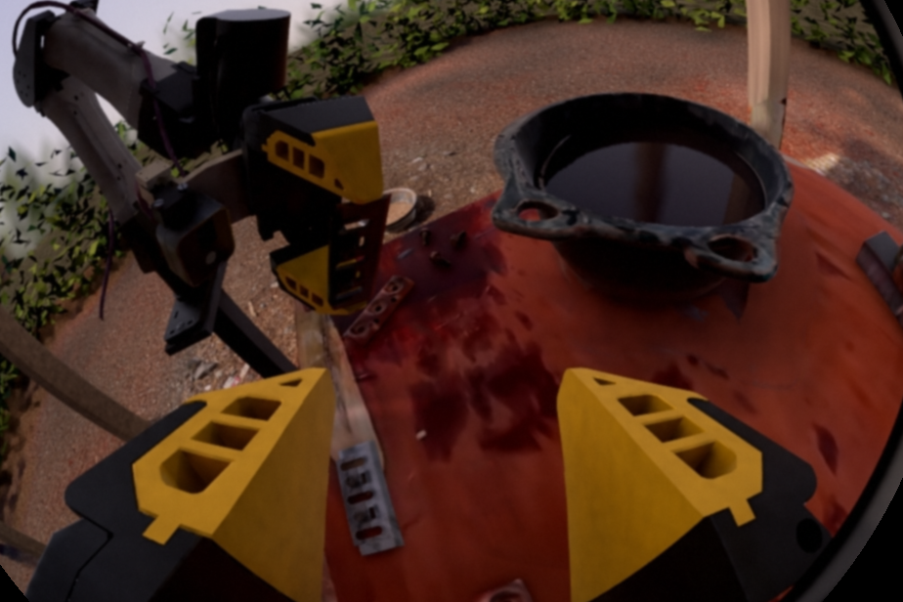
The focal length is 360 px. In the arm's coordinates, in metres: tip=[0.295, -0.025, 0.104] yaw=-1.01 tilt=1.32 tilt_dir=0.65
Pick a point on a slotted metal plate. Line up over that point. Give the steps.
Slotted metal plate: at (346, 251)
Going straight down, the gripper lands at: (512, 488)
Gap right in the image ≈ -0.052 m
Gap up in the image ≈ 0.086 m
Image right, in the arm's axes = (cos(yaw), sin(yaw)) = (cos(-1.01), sin(-1.01)) = (0.532, -0.847)
Image up, in the arm's axes = (-sin(yaw), cos(yaw)) = (0.847, 0.532)
Move = gap right · image right + gap up · image up = -0.052 · (0.532, -0.847) + 0.086 · (0.847, 0.532) = (0.045, 0.090) m
New position = tip + move = (0.295, -0.025) + (0.045, 0.090) = (0.340, 0.065) m
Distance to move = √(0.045² + 0.090²) = 0.101 m
Already lined up (within 0.02 m)? 0.101 ≥ 0.02, so no
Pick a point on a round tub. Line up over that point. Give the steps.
Round tub: at (657, 219)
Going straight down, the gripper lands at: (512, 488)
Gap right in the image ≈ 0.134 m
Gap up in the image ≈ 0.137 m
Image right, in the arm's axes = (cos(yaw), sin(yaw)) = (cos(-1.01), sin(-1.01)) = (0.532, -0.847)
Image up, in the arm's axes = (-sin(yaw), cos(yaw)) = (0.847, 0.532)
Move = gap right · image right + gap up · image up = 0.134 · (0.532, -0.847) + 0.137 · (0.847, 0.532) = (0.187, -0.041) m
New position = tip + move = (0.295, -0.025) + (0.187, -0.041) = (0.482, -0.066) m
Distance to move = √(0.187² + (-0.041)²) = 0.191 m
Already lined up (within 0.02 m)? 0.191 ≥ 0.02, so no
